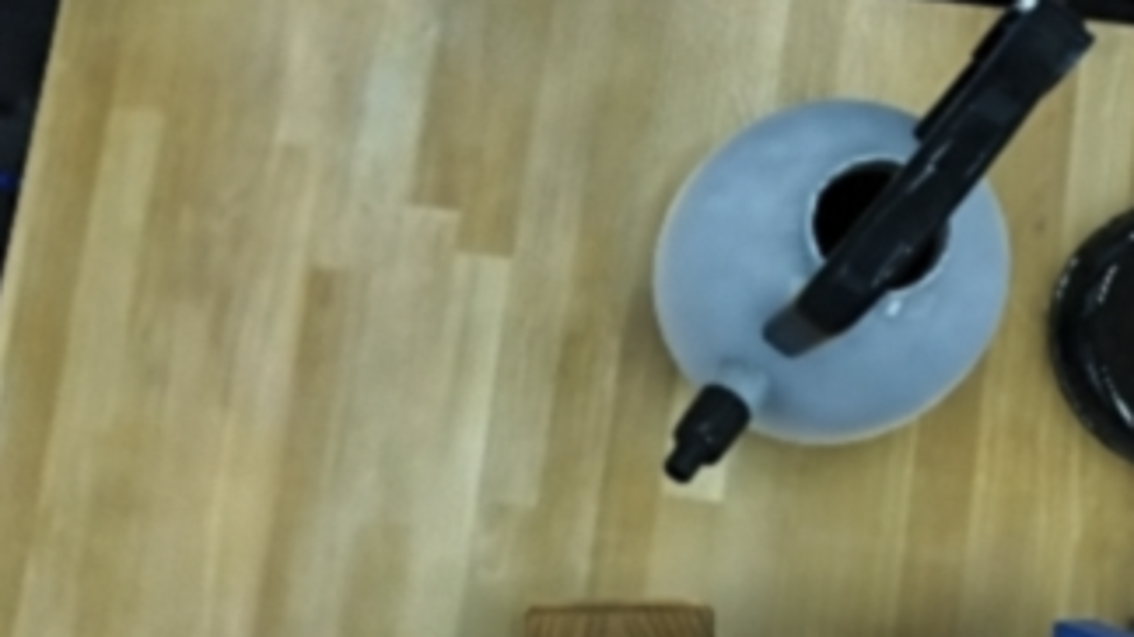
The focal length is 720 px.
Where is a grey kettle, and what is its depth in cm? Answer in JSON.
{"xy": [831, 302], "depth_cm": 19.1}
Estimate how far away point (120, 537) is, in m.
0.325
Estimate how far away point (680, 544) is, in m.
0.318
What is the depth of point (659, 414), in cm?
32.3
